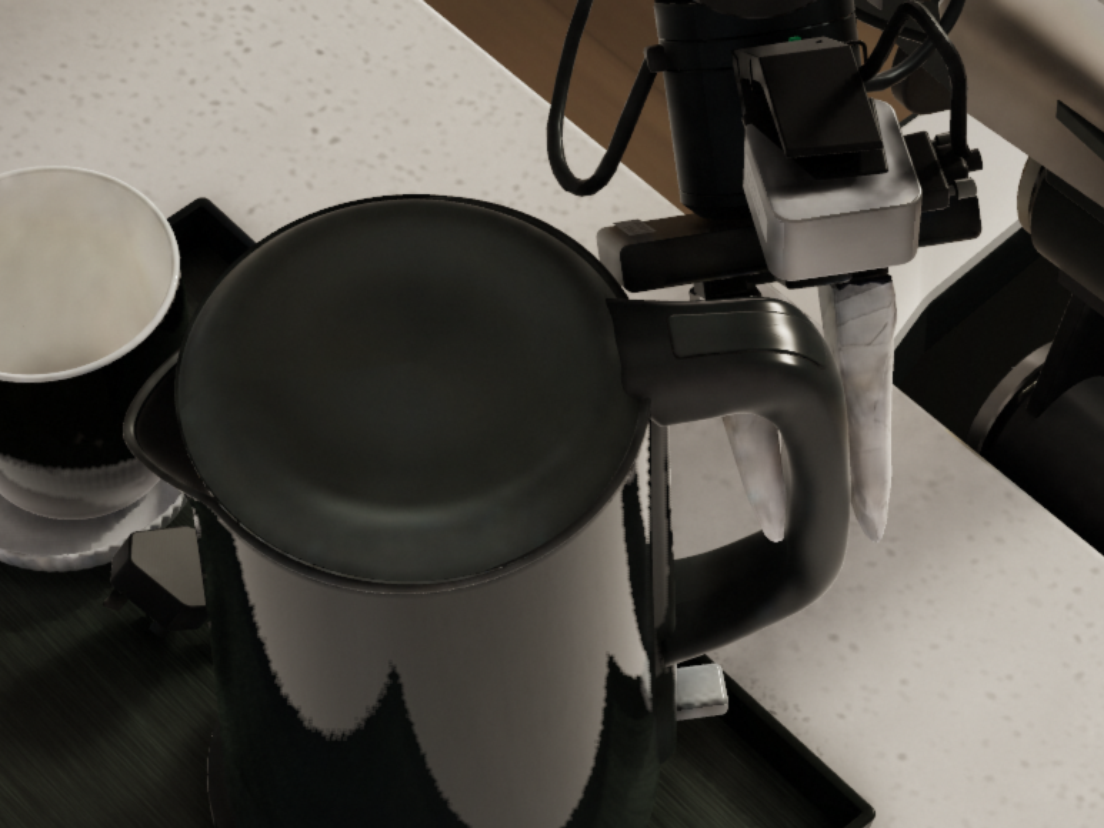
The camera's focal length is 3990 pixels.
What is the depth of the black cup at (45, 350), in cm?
135.3
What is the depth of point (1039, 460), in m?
2.192
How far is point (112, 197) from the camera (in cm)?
134.2
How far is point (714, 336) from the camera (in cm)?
111.8
